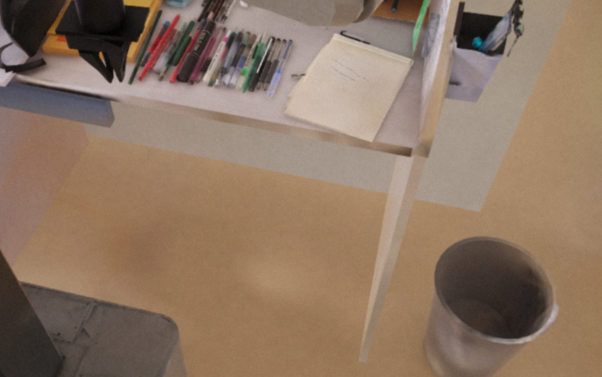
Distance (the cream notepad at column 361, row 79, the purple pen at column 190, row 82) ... 25 cm.
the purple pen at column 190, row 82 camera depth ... 91 cm.
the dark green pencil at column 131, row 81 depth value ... 91 cm.
